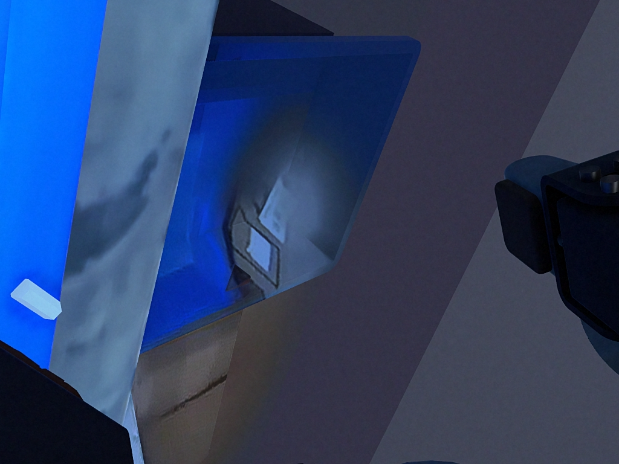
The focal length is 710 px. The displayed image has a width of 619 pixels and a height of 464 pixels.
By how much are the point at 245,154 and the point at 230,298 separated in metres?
0.180

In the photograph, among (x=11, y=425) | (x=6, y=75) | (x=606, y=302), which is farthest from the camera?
(x=606, y=302)

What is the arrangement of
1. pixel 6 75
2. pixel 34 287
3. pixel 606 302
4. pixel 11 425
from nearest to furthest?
pixel 11 425 → pixel 6 75 → pixel 34 287 → pixel 606 302

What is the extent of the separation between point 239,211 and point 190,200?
10.7 centimetres

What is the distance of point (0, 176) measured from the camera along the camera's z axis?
0.095 m

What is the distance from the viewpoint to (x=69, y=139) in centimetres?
10.1

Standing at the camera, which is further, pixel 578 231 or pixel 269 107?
pixel 269 107

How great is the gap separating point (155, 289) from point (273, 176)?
248 millimetres

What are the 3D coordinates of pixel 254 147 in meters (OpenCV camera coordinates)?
(-0.069, -0.107, 0.895)

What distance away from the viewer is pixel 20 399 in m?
0.071

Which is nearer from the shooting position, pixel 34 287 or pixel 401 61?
pixel 34 287

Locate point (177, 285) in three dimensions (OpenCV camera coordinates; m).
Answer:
(-0.154, 0.063, 0.828)

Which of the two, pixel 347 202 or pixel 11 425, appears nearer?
pixel 11 425

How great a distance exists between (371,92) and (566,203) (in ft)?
2.577

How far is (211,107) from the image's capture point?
0.791 metres

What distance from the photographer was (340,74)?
910 millimetres

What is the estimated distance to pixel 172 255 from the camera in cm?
85.6

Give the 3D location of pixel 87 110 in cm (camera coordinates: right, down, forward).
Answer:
(-3.2, -1.7, 10.1)

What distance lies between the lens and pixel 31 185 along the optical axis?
0.329 feet

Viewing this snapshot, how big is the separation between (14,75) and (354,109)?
2.784 ft

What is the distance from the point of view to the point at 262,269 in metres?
0.924

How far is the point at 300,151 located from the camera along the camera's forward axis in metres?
0.970

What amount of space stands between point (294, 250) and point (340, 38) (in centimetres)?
33.7
